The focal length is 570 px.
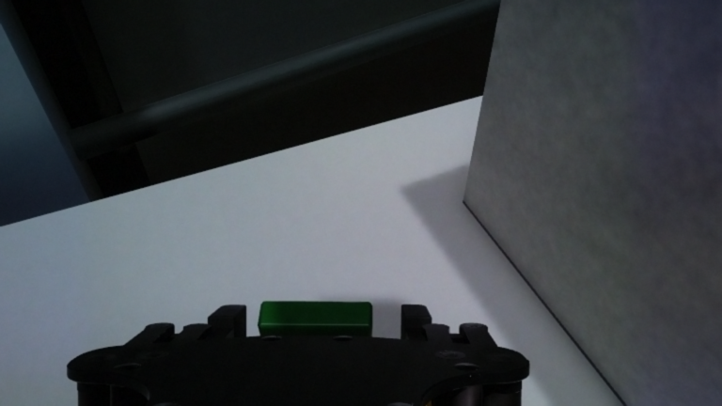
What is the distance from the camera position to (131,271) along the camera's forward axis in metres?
0.285

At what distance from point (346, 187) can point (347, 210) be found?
0.017 m

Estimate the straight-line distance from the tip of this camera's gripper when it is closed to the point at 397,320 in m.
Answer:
0.091

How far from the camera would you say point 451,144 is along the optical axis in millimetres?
349

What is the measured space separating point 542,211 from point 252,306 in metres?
0.139

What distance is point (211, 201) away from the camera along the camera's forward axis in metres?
0.317

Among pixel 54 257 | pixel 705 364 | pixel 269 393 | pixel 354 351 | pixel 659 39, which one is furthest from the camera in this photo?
pixel 54 257

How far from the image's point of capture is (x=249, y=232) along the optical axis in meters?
0.302

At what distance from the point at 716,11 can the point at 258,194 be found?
0.232 m

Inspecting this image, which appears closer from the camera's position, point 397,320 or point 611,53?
point 611,53

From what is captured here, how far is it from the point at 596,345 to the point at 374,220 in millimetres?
124

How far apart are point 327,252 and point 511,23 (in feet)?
0.457

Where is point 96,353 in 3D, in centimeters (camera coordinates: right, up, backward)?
(-5.4, -3.1, -11.7)

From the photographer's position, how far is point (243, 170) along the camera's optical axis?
0.333 meters

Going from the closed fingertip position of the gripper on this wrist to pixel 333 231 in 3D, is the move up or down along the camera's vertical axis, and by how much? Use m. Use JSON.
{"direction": "up", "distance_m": 0.027}

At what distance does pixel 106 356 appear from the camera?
4.50 inches

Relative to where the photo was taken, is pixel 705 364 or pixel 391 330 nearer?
pixel 705 364

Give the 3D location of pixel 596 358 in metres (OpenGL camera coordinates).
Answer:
(0.100, -0.066, -0.245)

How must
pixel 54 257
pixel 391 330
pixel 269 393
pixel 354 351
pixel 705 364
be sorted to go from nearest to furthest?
pixel 269 393 < pixel 354 351 < pixel 705 364 < pixel 391 330 < pixel 54 257

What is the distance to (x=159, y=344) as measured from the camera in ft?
0.407

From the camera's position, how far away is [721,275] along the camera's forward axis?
172 millimetres

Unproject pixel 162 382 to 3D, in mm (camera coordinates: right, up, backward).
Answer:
(-34, -31, -99)

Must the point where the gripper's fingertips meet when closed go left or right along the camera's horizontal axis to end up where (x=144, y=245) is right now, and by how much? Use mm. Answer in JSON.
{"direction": "left", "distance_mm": 99}

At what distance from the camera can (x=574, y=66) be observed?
202 millimetres

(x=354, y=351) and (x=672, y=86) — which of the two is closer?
(x=354, y=351)

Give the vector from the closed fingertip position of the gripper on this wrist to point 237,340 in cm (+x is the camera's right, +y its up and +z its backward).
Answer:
(-1.5, 1.1, 5.3)

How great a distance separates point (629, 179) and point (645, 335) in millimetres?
61
